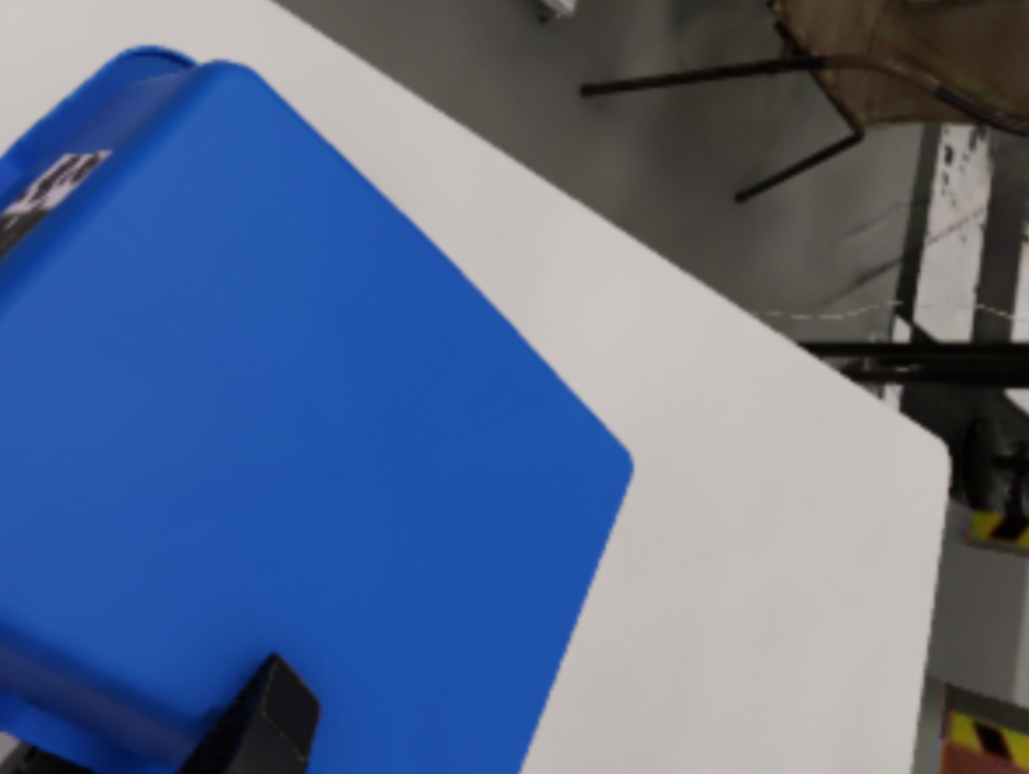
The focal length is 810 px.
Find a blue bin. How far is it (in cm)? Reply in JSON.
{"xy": [113, 313], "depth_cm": 25.0}
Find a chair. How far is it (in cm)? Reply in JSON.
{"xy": [901, 50], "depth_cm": 166.2}
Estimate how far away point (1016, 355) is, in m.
1.47
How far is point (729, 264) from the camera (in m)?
1.97
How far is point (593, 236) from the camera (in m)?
0.62
